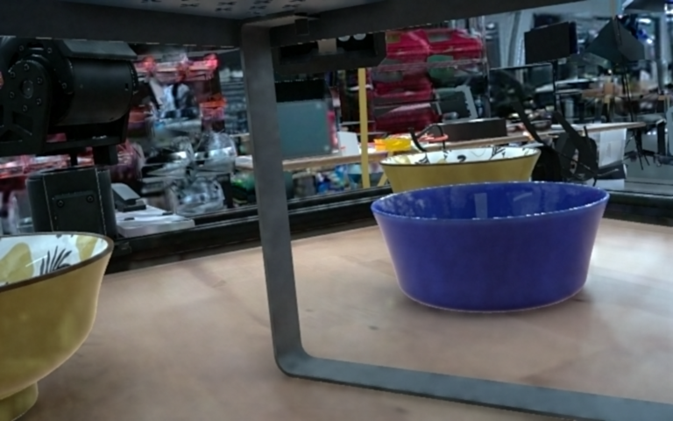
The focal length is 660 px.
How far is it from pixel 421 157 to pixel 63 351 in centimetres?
37.9

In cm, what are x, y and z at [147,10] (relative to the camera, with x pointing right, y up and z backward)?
(-5.8, 6.1, -20.3)

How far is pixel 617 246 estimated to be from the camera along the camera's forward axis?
1.366 ft

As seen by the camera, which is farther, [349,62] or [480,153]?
[480,153]

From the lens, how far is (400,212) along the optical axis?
1.246ft

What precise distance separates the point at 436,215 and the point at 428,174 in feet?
0.231

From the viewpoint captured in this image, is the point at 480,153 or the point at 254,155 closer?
the point at 254,155

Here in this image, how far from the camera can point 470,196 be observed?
39.9 centimetres

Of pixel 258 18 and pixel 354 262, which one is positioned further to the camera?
pixel 354 262

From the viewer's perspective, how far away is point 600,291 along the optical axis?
0.328 meters

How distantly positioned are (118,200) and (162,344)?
1.150 ft

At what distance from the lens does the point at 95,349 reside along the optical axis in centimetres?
30.7

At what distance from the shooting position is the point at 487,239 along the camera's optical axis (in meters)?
0.291

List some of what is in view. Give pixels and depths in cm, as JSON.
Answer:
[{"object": "blue bowl", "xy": [476, 225], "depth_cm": 28.9}]

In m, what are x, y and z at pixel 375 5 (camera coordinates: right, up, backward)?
(0.013, 0.071, -0.230)

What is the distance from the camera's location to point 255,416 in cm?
22.5

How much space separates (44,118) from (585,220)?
329 millimetres

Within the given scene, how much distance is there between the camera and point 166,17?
0.210m
